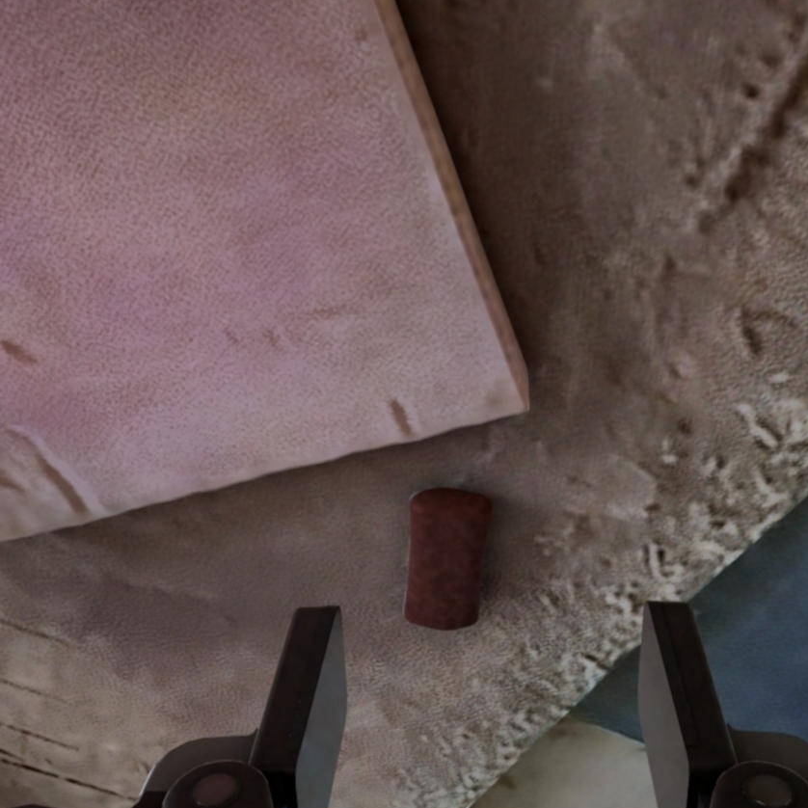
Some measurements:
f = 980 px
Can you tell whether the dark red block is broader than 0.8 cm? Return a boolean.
True
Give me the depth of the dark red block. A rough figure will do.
23 cm.
